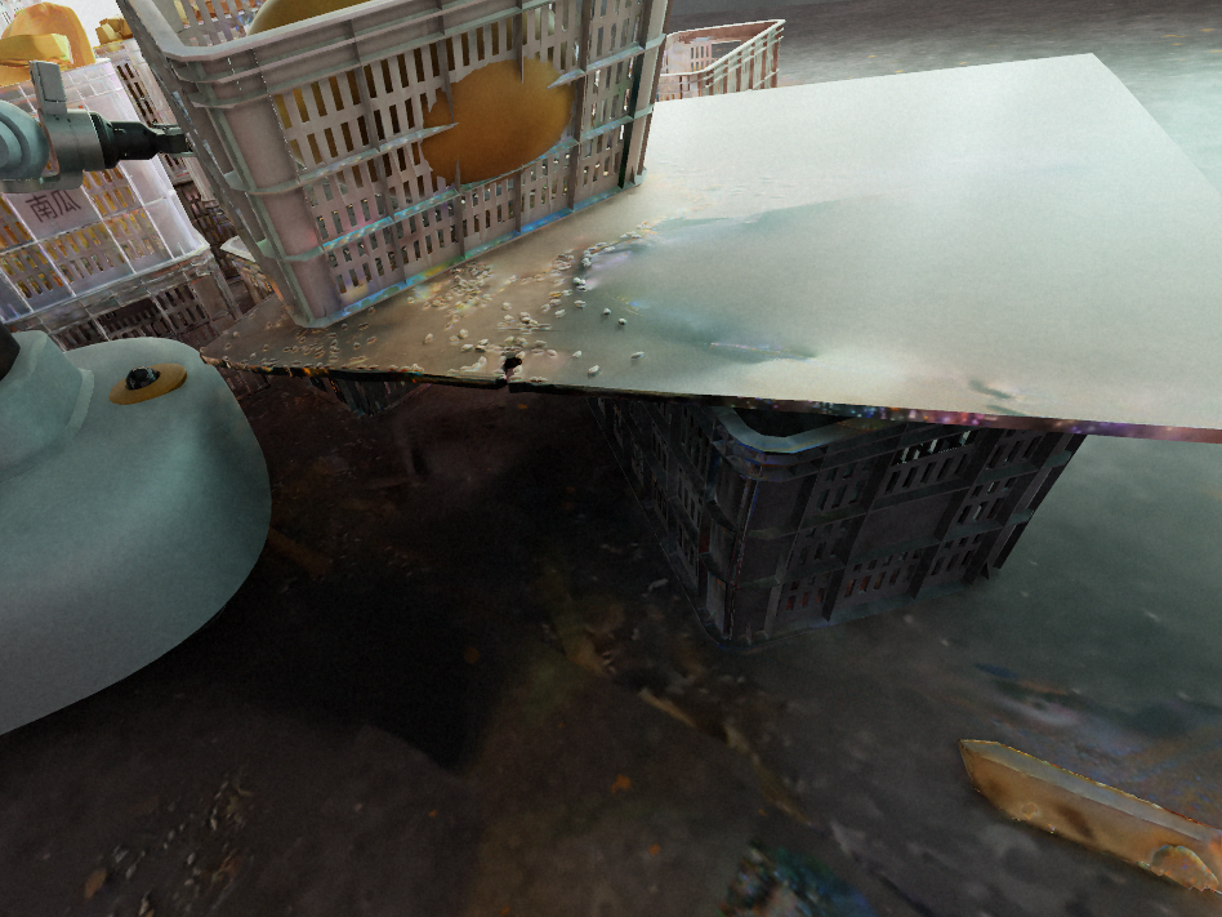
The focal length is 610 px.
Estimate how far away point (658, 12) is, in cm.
66.2
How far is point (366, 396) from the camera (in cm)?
109.6
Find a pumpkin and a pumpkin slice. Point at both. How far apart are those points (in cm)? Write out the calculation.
Pumpkin: pixel (486, 120), depth ≈ 62.1 cm
Pumpkin slice: pixel (989, 771), depth ≈ 50.5 cm
Gap across the image ≈ 73.5 cm
Depth gap = 62.1 - 50.5 = 11.6 cm
Total distance = √(gap across the image² + depth gap²) = √(73.5² + 11.6²) = 74.4 cm
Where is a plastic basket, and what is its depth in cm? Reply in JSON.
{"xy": [261, 177], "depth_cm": 55.6}
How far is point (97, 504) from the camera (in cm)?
62.6
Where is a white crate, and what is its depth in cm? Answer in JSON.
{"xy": [39, 223], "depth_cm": 95.3}
